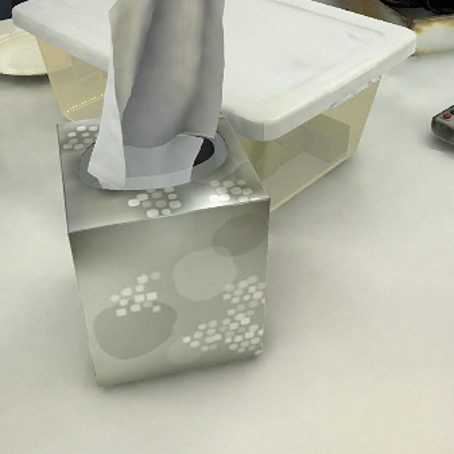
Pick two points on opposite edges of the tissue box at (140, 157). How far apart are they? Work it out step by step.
Real span ≈ 10.7 cm
Edges: (62, 172), (238, 140)
Apparent span = √((238 − 62)² + (172 − 140)²) = 179 px
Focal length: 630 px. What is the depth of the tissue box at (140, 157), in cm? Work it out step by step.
Depth = focal length × real span ÷ apparent span = 630 × 10.7 ÷ 179 = 37.7 cm
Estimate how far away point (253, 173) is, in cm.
35.4
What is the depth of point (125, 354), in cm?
38.5
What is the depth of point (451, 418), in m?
0.368
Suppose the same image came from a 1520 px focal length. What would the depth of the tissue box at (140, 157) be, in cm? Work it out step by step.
Depth = focal length × real span ÷ apparent span = 1520 × 10.7 ÷ 179 = 90.9 cm
